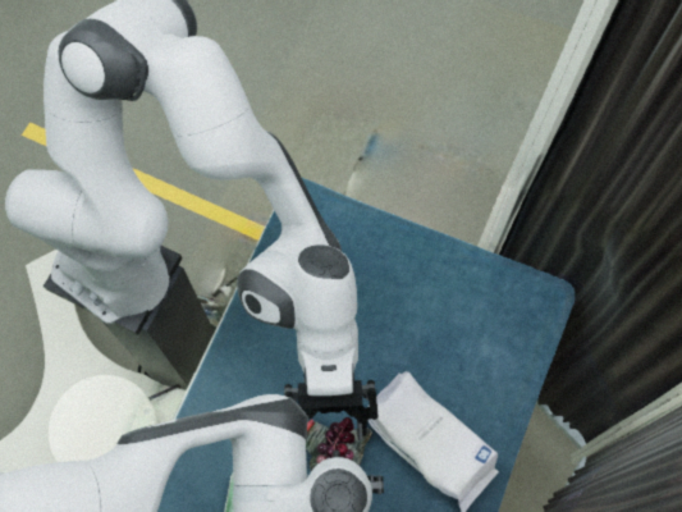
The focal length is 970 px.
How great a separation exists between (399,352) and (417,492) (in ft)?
0.83

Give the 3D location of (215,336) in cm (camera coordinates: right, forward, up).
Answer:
(-23.3, 180.0, -14.9)

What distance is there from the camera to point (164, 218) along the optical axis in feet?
4.87

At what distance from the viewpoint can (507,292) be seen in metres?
1.82

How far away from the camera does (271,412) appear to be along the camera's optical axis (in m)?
1.23

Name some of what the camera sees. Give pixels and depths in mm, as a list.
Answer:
- white tissue pack [419,432]: 1631 mm

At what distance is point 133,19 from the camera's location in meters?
1.24

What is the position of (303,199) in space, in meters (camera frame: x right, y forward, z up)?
(-0.054, 1.401, 0.082)

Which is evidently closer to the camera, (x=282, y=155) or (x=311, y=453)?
(x=282, y=155)

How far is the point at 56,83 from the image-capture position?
1322 mm

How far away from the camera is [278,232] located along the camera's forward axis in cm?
186.7

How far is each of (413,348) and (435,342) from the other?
42mm

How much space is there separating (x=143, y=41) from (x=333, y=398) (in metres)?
0.55

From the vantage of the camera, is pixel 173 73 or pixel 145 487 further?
pixel 173 73

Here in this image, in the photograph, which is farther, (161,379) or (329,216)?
(161,379)

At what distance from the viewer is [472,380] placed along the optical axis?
69.63 inches

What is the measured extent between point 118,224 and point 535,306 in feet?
2.63

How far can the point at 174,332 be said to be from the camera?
1980mm
